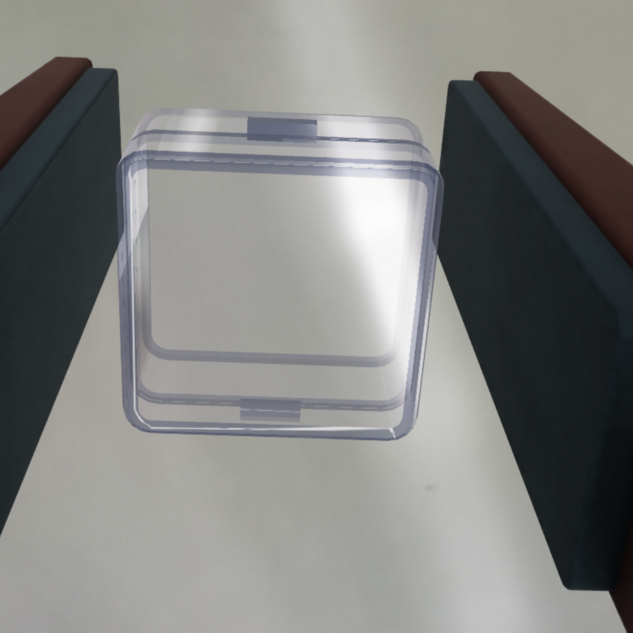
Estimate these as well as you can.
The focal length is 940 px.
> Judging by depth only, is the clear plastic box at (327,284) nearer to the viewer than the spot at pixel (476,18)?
Yep.
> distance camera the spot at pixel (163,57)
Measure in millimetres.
Somewhere near 226 mm.
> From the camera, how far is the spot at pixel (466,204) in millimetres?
That's 93 mm.
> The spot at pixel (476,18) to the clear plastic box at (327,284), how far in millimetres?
Straight line: 137 mm.
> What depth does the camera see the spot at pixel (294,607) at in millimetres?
Its depth is about 304 mm.
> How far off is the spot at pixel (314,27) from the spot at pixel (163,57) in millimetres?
I get 37 mm.
